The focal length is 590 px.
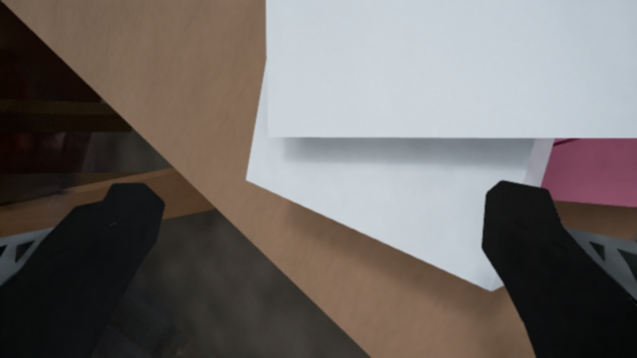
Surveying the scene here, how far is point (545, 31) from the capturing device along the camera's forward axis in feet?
0.450

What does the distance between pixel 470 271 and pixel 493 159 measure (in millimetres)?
33

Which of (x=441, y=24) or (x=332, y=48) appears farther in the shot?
(x=332, y=48)

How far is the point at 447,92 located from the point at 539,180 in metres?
0.041

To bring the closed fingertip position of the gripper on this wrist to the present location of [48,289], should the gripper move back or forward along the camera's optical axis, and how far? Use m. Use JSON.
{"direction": "back", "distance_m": 0.037}

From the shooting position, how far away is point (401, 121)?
0.537ft

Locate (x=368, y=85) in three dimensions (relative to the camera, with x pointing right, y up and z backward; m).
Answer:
(0.015, 0.027, -0.170)

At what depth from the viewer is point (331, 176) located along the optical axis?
20.2cm

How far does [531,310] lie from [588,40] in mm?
68

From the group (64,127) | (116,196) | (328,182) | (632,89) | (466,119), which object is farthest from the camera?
(64,127)

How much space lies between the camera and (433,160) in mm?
176

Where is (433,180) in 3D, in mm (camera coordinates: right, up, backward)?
(35, 0, -177)

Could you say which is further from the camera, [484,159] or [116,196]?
[484,159]

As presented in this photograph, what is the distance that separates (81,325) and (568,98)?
112mm

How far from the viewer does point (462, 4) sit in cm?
15.0

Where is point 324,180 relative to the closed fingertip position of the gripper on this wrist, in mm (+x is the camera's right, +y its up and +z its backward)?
(5, 4, -87)

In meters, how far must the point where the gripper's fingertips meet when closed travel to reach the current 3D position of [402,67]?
0.063

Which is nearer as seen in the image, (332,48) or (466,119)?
(466,119)

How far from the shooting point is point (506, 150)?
16.2 cm

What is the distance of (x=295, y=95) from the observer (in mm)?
189

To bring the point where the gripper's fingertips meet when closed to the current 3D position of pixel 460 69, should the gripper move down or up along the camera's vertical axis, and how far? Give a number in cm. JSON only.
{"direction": "up", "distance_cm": 3.3}

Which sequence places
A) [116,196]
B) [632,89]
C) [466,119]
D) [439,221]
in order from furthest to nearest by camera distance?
1. [439,221]
2. [466,119]
3. [632,89]
4. [116,196]

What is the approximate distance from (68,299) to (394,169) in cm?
11.8

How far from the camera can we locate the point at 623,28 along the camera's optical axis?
0.127 metres

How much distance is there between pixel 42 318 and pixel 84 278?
1.2 centimetres

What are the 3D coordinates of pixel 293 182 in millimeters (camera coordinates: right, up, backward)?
(-9, -1, -214)

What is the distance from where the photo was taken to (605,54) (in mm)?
129
